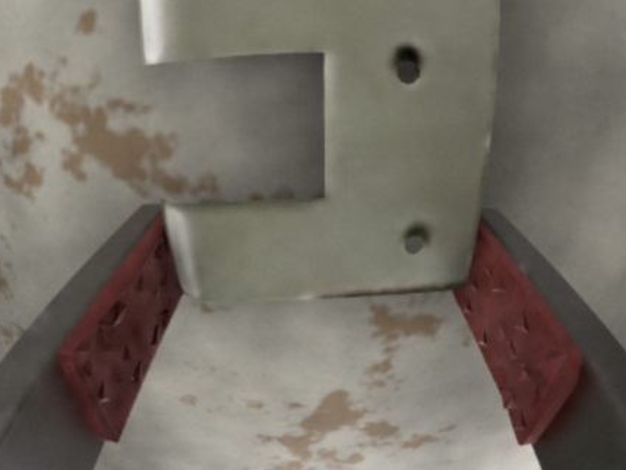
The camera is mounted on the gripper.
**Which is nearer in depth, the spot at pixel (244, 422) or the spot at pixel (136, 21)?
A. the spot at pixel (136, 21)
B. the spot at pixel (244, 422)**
A.

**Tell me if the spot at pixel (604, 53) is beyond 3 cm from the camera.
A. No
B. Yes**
B.

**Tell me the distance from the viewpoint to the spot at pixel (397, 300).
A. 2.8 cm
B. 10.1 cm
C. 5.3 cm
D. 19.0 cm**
B.

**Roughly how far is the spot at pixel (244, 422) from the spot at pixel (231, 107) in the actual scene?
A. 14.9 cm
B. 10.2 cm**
B.

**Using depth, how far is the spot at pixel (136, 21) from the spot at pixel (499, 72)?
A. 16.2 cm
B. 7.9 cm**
B.

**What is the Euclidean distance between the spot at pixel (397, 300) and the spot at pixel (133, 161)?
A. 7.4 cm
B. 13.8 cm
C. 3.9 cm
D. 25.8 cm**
A.

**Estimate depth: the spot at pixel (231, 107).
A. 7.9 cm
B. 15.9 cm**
A.

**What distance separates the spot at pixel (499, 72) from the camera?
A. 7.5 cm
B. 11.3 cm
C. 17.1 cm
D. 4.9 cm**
A.

